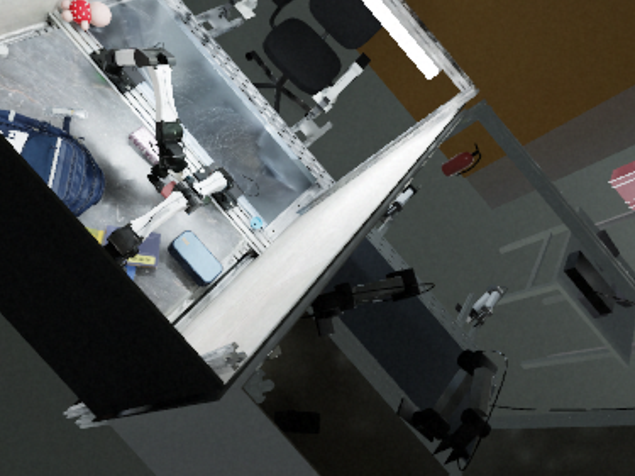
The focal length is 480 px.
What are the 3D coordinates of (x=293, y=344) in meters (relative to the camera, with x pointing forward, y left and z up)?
(1.862, 0.096, -0.398)

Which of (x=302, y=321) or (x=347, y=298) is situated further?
(x=302, y=321)

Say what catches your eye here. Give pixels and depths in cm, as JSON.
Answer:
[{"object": "blue pencil case", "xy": [210, 268], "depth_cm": 170.8}, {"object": "plush toy", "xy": [80, 7], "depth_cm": 171.9}]

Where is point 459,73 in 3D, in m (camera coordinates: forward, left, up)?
(1.305, -0.395, 0.463)

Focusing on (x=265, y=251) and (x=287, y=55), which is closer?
(x=265, y=251)

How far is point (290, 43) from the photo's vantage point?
2832 mm

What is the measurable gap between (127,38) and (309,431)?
5.474 feet

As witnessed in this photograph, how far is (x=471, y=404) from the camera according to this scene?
184.2 centimetres

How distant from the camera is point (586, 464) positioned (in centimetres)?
173.8

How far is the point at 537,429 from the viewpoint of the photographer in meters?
2.007

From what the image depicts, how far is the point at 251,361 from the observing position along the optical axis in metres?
0.758

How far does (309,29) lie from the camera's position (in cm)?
297.1

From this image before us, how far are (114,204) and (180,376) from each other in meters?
1.030

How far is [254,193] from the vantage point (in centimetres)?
197.8

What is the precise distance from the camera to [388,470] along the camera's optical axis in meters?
1.916

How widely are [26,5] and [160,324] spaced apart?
1.550 metres

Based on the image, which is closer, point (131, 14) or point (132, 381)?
point (132, 381)

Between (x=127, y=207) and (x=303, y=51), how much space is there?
5.597 feet
